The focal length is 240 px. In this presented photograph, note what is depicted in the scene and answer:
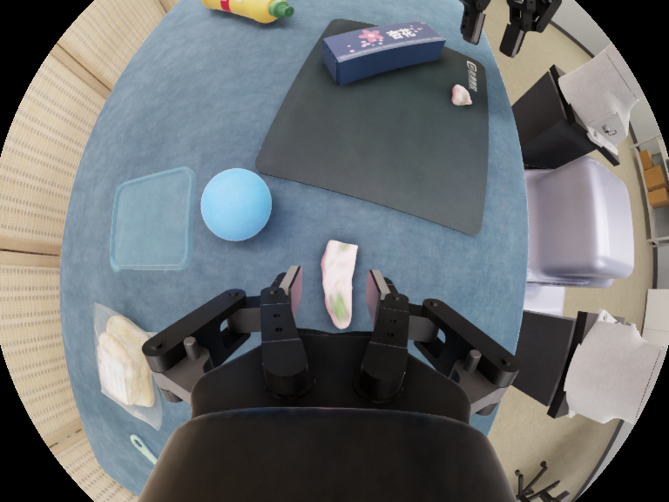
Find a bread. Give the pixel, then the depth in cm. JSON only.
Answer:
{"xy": [138, 388], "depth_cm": 17.4}

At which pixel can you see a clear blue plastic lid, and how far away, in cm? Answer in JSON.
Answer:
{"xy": [154, 213], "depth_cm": 21.8}

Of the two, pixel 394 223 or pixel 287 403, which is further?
pixel 394 223

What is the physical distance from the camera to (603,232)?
0.201m

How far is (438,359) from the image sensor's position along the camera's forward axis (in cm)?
9.3

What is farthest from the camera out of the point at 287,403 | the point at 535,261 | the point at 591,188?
the point at 535,261

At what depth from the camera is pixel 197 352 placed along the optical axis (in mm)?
70

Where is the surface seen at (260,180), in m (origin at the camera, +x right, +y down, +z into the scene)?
(-0.061, -0.057, 0.183)

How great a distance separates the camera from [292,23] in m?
0.248

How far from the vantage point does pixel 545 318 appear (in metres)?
0.280

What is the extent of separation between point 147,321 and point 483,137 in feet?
1.514

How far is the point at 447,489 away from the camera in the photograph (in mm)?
15

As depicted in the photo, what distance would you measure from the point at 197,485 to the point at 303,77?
1.065 feet

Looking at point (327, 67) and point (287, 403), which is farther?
point (327, 67)

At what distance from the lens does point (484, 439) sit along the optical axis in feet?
0.084

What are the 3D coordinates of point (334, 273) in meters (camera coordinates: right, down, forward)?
(0.000, 0.019, 0.208)

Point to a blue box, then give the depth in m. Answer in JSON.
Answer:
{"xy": [400, 46], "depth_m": 0.199}

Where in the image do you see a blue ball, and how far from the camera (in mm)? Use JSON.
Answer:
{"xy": [232, 213], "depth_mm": 166}

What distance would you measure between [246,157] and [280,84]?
10.6 cm

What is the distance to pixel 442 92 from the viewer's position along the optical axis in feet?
0.773

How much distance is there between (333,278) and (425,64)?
30.7 cm
